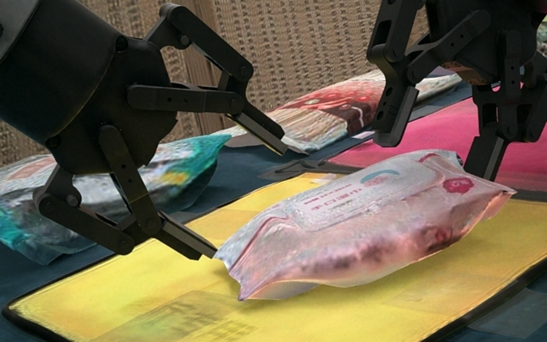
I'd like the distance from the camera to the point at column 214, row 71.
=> roughly 127.3 cm
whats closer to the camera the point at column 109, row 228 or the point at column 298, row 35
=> the point at column 109, row 228
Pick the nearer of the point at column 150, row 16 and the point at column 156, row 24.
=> the point at column 156, row 24
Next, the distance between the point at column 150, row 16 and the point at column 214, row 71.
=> roughly 10.1 cm
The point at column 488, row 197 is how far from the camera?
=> roughly 61.1 cm
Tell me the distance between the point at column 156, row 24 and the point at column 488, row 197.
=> roughly 21.5 cm
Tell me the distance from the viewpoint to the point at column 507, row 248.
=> roughly 62.3 cm
